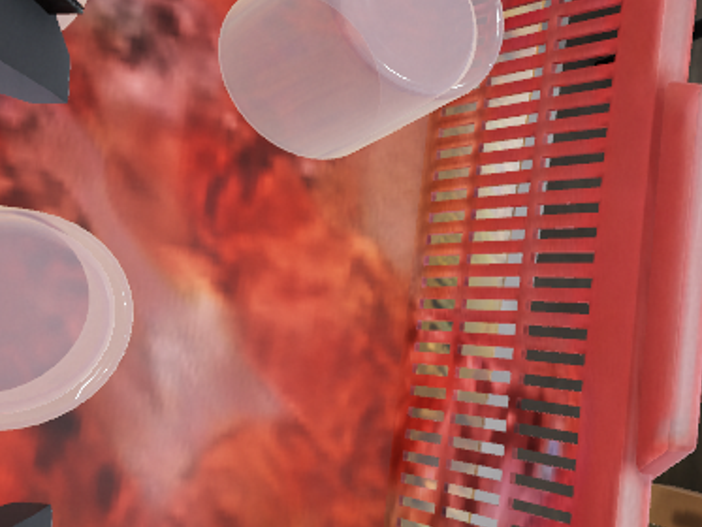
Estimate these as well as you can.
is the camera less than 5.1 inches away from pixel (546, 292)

No.

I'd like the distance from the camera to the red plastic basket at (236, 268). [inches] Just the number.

13.1

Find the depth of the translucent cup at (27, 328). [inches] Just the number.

8.7

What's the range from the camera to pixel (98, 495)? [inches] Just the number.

12.3

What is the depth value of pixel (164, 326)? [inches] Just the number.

12.7

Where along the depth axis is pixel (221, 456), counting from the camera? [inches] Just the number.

12.9

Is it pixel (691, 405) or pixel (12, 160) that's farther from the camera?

pixel (12, 160)

